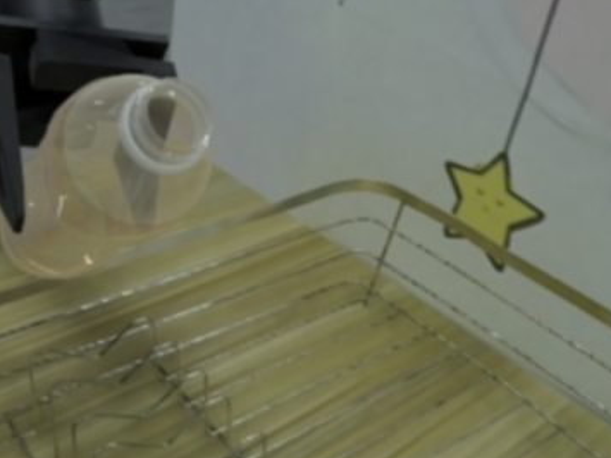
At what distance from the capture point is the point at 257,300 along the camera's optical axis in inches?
25.14

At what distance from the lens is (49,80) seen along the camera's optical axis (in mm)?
384

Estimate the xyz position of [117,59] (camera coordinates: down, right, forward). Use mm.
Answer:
(-86, -96, 398)

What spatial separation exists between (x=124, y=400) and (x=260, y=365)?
103 mm

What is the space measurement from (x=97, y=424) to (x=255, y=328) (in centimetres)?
15.1

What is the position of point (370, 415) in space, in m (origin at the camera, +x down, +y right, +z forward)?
(0.131, 0.045, 0.548)

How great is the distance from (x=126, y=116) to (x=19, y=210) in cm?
11.3

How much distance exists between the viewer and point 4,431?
1.611 feet

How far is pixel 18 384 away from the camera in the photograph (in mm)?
526

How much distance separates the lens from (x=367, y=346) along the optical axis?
0.609m

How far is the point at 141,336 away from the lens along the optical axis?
583 mm

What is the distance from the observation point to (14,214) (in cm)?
34.9

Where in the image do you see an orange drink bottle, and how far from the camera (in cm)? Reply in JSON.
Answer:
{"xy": [117, 133], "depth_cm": 27.0}

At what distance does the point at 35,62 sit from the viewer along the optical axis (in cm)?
37.7
